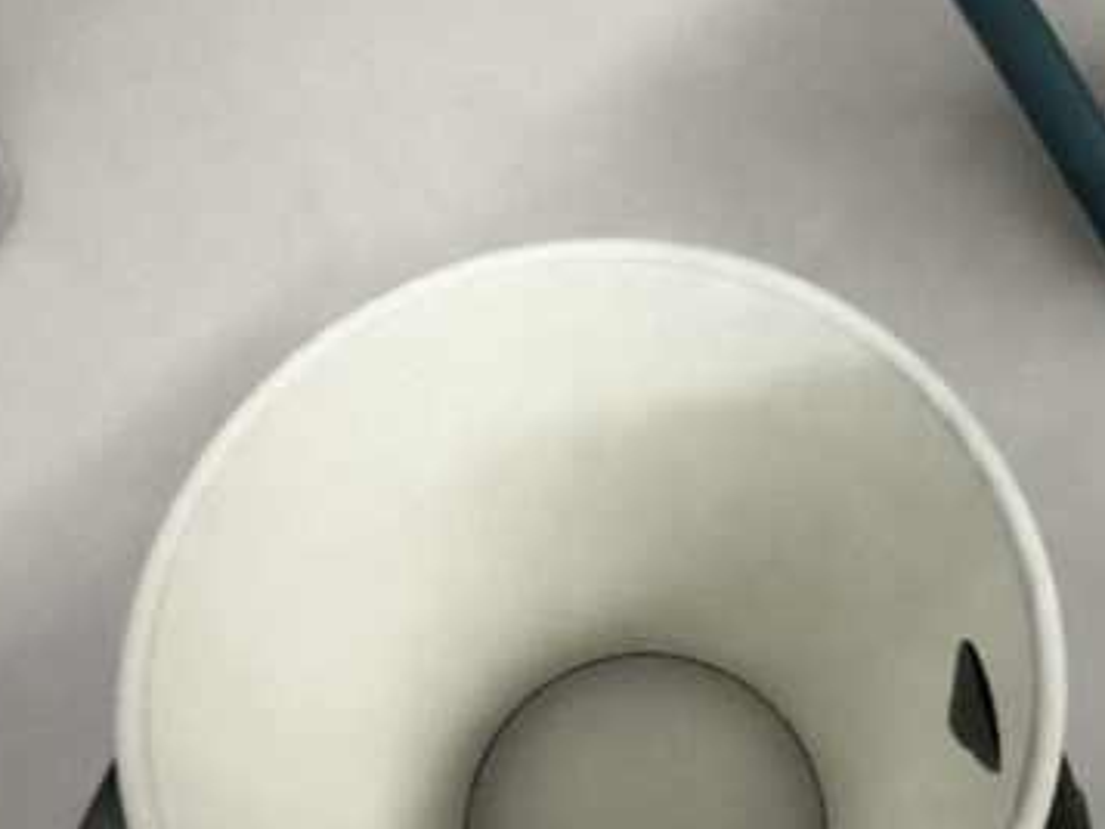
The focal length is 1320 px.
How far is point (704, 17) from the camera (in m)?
0.322
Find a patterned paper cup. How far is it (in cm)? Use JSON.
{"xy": [366, 672], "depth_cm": 17.5}
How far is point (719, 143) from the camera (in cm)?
30.5
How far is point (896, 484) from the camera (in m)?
0.149
